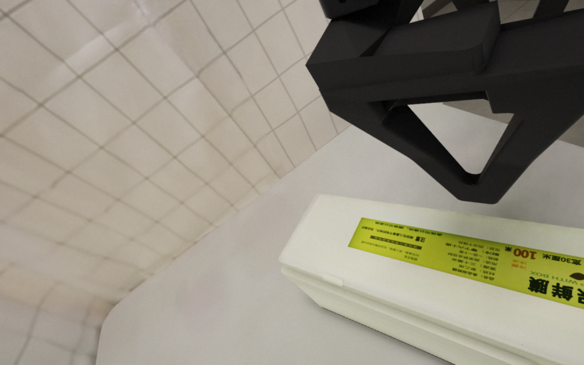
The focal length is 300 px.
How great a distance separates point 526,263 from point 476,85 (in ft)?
0.496

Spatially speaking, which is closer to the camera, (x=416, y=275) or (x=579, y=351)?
(x=579, y=351)

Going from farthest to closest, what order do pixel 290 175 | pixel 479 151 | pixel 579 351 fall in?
pixel 290 175, pixel 479 151, pixel 579 351

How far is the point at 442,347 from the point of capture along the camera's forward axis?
208 millimetres

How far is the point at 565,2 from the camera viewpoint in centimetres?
13.1

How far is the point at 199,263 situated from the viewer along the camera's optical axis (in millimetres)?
449

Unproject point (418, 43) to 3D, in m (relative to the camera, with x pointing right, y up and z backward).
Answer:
(0.031, 0.034, -0.073)

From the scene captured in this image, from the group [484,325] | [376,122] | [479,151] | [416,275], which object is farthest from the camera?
[479,151]

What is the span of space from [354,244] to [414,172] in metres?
0.182

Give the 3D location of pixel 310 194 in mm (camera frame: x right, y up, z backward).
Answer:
(27, -17, -431)

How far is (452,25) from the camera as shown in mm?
71

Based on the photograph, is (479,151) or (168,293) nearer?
(479,151)

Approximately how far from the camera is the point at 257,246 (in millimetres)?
413

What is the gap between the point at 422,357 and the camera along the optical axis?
0.238 metres

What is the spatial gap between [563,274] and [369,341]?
0.160m

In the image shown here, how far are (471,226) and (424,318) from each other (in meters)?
0.066

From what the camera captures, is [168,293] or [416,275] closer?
[416,275]

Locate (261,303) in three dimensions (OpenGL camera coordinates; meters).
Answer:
(-0.035, -0.140, -0.346)

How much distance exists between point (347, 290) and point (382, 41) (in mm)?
181

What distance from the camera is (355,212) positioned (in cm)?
25.1

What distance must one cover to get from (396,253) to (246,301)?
218 mm

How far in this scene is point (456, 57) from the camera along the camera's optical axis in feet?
0.210

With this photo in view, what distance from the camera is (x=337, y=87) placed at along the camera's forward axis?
8.8cm
